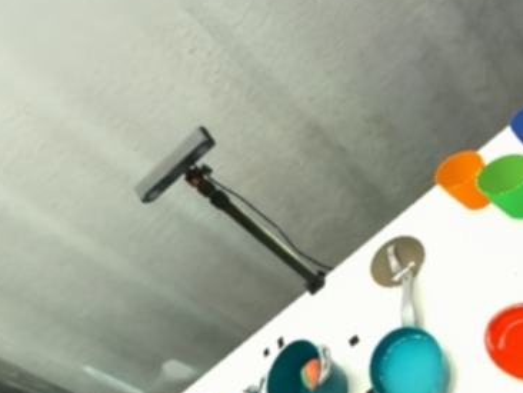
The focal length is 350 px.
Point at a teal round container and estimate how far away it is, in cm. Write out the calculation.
Location: (416, 382)
Opposite edges: (370, 361), (431, 335)
Size in pixels = √((431 − 370)² + (361 − 335)²) = 66 px
Physical size ≈ 10.0 cm
Distance = focal length × physical size ÷ size in pixels = 350 × 10.0 ÷ 66 = 53.0 cm
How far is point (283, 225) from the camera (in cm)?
119.9
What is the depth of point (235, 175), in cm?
109.6
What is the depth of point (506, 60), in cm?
102.3
